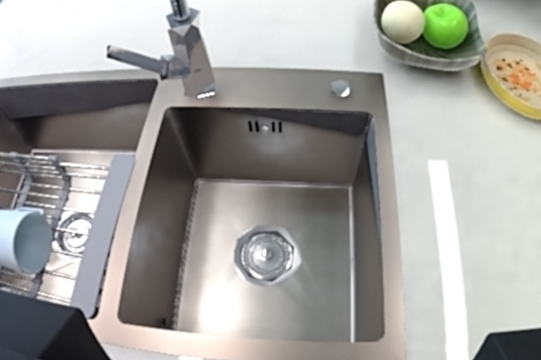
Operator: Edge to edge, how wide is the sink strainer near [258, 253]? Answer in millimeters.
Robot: Around 83 mm.
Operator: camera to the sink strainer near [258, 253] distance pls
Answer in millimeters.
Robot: Around 647 mm.
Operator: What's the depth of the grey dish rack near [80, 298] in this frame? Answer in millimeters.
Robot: Around 398 mm.
